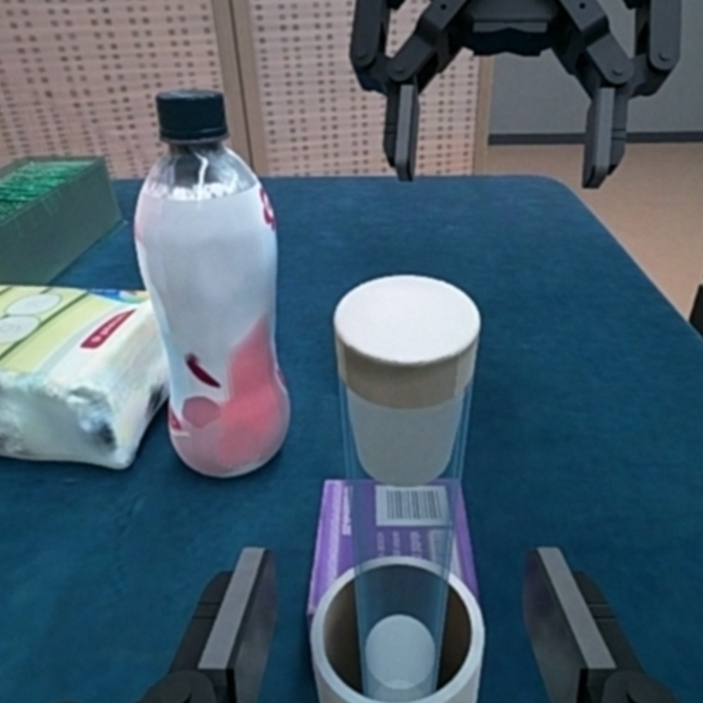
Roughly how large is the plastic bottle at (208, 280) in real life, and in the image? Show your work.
Physical size ≈ 18.0 cm
Opposite edges: (198, 139), (224, 477)
Apparent size = sqrt((224 - 198)^2 + (477 - 139)^2) = 339 px
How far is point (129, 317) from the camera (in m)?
0.36
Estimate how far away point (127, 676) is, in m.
0.24
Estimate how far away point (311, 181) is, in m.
0.86
